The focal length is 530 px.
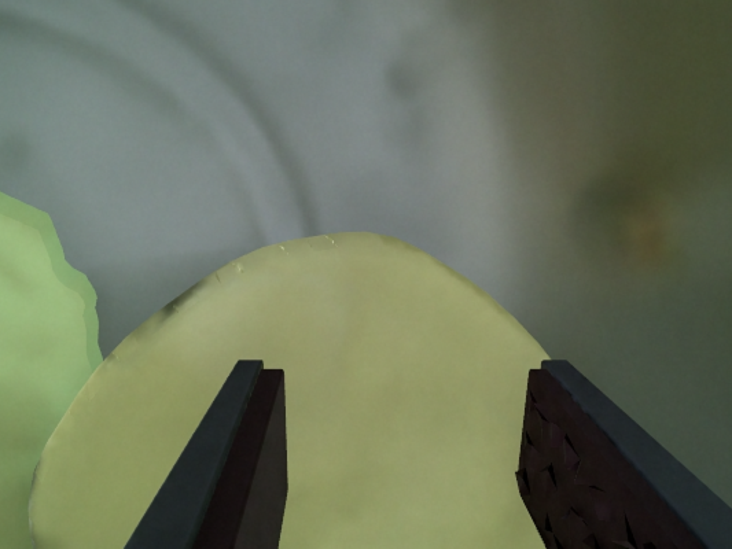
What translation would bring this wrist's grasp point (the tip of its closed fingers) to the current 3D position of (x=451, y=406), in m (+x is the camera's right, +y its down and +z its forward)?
(0.013, 0.006, 0.038)

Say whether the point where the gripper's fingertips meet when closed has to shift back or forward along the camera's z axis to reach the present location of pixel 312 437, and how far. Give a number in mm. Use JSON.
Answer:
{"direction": "forward", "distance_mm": 39}

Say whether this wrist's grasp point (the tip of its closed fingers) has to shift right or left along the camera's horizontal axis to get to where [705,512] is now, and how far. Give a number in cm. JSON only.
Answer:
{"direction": "right", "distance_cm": 2.2}

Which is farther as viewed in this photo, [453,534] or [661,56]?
[453,534]

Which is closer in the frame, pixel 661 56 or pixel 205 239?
pixel 661 56

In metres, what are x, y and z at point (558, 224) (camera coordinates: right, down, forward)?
(0.037, -0.010, 0.103)

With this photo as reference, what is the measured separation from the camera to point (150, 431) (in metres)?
0.103

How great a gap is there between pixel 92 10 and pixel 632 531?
0.106m

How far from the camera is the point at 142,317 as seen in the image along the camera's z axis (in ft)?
0.357

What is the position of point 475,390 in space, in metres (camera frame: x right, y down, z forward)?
(0.023, 0.024, 0.110)

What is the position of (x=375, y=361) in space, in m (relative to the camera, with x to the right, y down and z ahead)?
(0.002, 0.018, 0.111)

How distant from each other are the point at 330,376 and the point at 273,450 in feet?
0.163

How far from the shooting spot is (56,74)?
91 mm

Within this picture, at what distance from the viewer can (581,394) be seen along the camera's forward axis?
0.063m

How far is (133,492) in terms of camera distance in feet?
0.346

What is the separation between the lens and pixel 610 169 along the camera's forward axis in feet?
0.301

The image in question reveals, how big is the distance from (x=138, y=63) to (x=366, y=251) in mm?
54

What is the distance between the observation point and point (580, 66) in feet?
0.288

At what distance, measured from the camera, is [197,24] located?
0.304 ft

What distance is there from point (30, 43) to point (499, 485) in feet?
0.396

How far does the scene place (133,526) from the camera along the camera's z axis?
107 millimetres

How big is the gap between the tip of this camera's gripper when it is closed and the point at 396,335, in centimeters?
3.8

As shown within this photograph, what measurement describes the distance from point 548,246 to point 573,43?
0.122 feet

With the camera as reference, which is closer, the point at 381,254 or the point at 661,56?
the point at 661,56

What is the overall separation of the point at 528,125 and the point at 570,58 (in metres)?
0.014
